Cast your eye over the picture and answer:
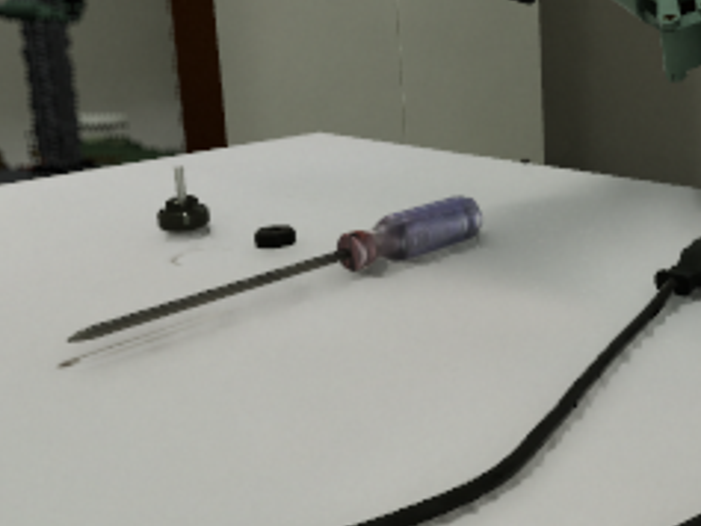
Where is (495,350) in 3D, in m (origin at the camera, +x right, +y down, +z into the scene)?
(0.048, 0.028, 0.300)

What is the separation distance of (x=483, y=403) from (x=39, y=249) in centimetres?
29.2

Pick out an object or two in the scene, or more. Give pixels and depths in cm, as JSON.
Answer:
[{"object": "black knob screw", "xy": [184, 211], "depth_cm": 47.4}, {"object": "screwdriver", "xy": [451, 214], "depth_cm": 41.4}]

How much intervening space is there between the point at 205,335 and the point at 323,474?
11.4 centimetres

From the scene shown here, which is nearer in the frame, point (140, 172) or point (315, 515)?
point (315, 515)

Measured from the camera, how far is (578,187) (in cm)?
52.0

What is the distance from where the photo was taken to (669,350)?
0.945 feet

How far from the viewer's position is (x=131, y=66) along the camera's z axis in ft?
5.612

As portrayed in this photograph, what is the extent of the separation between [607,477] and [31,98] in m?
1.584

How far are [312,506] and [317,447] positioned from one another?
28 millimetres

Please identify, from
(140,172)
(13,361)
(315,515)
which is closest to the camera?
(315,515)

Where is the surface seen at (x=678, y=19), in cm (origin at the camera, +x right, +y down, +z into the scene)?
(15.3, -11.3, 39.9)

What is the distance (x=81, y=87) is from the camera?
167.0 centimetres

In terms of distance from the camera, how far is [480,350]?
0.301 metres

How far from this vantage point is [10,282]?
0.421 metres

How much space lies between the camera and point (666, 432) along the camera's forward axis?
238 millimetres

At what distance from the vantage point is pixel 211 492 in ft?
0.759
